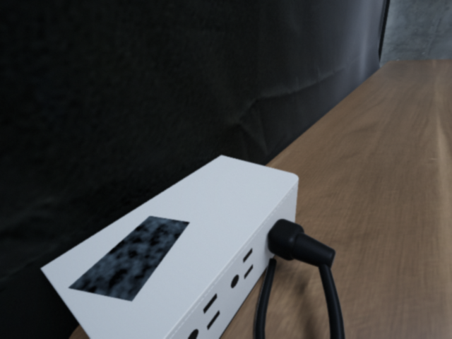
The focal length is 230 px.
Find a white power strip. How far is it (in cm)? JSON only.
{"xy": [154, 290], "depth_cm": 9.2}
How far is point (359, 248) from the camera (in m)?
0.157
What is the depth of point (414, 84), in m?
0.597
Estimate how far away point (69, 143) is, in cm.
10.4
